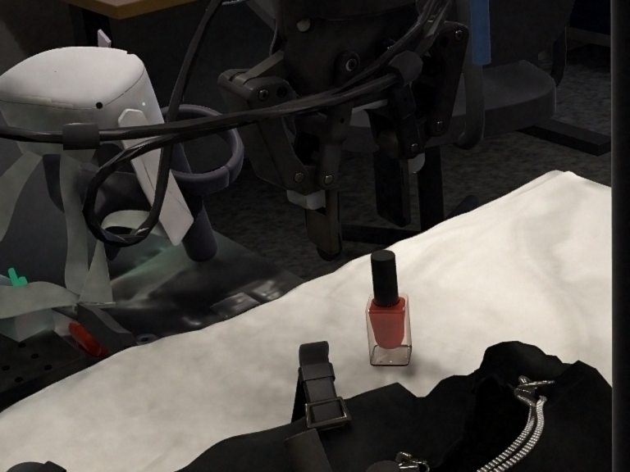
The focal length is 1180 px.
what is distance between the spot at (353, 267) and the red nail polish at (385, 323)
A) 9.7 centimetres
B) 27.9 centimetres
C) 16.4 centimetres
C) 16.4 centimetres
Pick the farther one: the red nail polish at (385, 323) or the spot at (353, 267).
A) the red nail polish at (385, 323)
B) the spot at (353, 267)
B) the spot at (353, 267)
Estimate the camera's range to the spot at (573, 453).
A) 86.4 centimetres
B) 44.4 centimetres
B) 44.4 centimetres
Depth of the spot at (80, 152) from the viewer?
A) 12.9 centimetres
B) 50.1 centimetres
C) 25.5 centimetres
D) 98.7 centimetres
D) 98.7 centimetres
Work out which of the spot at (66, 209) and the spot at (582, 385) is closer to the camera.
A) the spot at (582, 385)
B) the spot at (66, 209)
A) the spot at (582, 385)
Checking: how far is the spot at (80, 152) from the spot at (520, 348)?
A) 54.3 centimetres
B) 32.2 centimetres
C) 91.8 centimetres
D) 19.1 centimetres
A) 54.3 centimetres
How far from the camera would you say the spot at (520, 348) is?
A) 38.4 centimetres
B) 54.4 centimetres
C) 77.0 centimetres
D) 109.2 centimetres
B) 54.4 centimetres
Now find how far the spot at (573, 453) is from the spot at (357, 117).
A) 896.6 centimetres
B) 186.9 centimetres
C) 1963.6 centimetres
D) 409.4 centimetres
B) 186.9 centimetres
